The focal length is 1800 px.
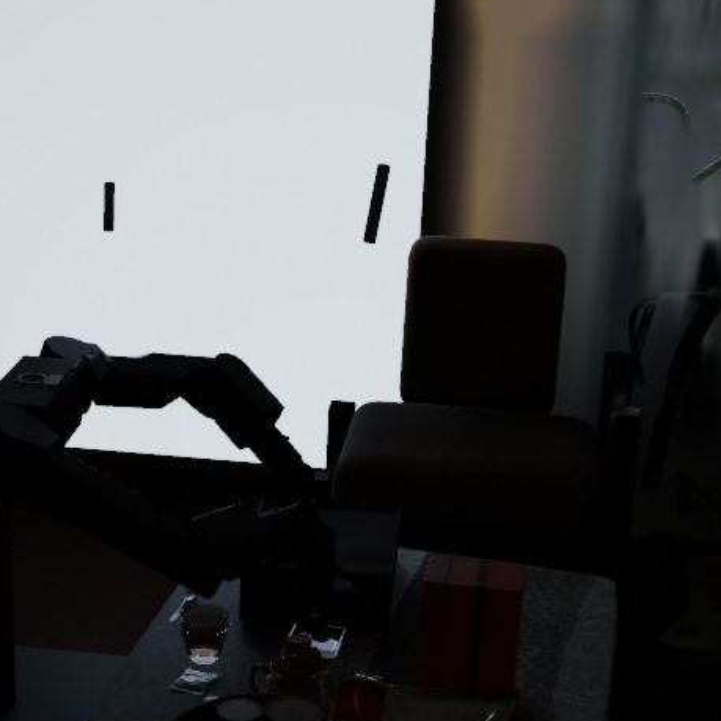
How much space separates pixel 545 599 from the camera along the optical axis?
3.52 metres

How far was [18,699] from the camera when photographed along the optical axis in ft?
11.15

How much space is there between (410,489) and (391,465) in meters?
0.07

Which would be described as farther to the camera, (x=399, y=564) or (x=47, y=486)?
(x=399, y=564)

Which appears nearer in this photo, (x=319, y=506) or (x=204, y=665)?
(x=204, y=665)

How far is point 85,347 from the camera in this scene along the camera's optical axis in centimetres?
332.5

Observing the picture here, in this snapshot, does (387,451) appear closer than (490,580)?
No

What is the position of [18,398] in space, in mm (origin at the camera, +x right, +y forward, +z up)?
(-575, 3013, -63)

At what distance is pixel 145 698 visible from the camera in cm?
305.7

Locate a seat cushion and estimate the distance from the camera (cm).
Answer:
(448,473), 405.5 cm

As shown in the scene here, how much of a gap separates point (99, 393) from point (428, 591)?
774mm

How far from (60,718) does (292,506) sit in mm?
650

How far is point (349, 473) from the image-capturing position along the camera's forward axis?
13.360ft

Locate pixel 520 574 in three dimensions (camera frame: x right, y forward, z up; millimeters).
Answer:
(269, 3010, -358)

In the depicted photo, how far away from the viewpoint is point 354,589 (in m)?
3.18

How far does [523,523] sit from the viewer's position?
160.13 inches

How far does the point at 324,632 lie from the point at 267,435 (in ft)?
1.39

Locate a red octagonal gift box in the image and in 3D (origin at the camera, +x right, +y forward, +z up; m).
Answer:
(442, 641), at (0.133, 2.912, -0.458)

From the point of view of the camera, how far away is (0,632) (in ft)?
10.79
